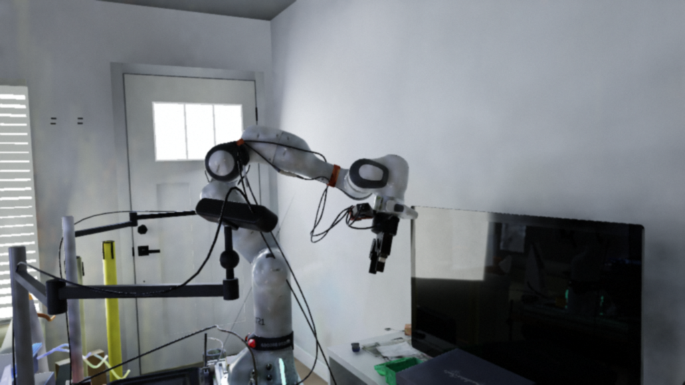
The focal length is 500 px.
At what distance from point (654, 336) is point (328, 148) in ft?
6.69

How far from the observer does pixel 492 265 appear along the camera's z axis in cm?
161.8

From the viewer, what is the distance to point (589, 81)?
1.54 metres

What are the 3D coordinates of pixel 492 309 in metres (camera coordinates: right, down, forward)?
(0.485, 0.379, 1.624)

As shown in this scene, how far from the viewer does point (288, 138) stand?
1410mm

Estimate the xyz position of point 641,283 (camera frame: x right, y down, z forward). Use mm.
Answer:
(707, 215, 1185)

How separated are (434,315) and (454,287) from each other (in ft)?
0.57

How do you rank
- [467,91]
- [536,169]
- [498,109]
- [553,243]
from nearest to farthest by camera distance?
[553,243] < [536,169] < [498,109] < [467,91]

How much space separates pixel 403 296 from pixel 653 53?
1.52m

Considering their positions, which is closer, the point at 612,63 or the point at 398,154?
the point at 612,63

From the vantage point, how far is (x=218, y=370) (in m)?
1.59

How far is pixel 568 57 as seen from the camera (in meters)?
1.60

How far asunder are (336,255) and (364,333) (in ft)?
1.64

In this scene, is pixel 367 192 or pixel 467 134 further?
pixel 467 134

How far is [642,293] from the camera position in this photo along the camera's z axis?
1.19 meters

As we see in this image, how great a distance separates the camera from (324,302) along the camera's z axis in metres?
3.24

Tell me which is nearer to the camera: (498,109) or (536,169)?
(536,169)

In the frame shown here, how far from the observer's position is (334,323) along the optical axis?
3134mm

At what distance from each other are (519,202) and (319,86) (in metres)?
1.69

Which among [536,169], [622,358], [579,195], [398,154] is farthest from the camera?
[398,154]

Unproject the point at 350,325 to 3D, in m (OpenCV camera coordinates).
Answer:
(0.045, 0.784, 2.954)

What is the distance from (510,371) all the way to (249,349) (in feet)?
2.66

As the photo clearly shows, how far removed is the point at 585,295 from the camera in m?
1.32
